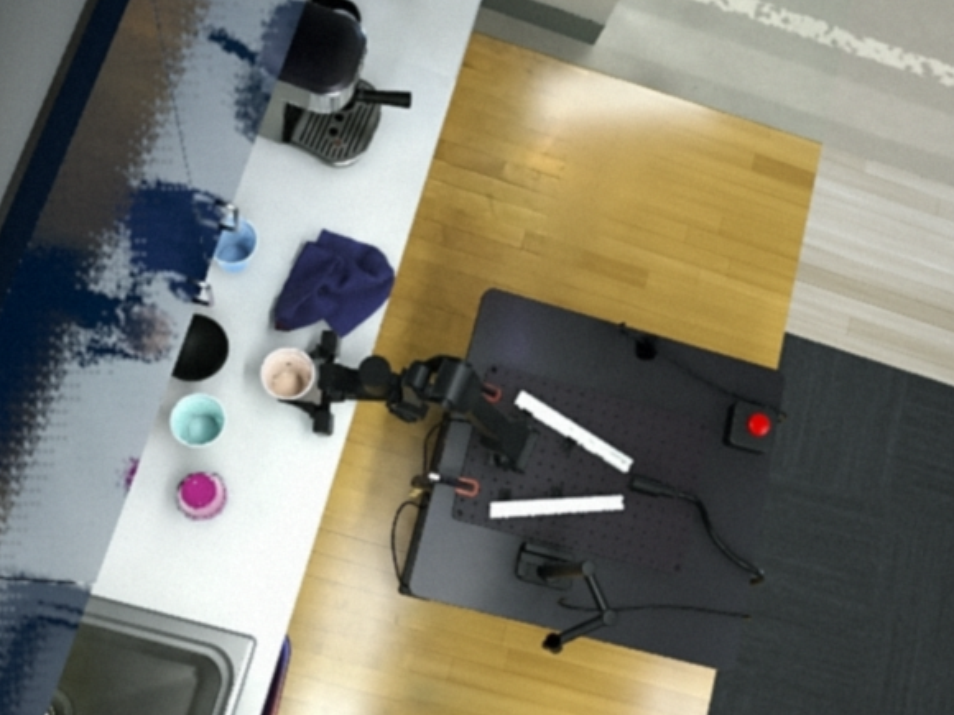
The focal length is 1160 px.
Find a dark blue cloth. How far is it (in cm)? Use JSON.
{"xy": [344, 272], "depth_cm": 217.7}
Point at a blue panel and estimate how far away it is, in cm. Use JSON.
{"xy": [60, 321], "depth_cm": 88.9}
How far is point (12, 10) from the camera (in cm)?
66.3
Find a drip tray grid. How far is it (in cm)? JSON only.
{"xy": [346, 112], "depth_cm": 224.4}
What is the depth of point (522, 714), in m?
2.931
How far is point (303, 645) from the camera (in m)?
2.851
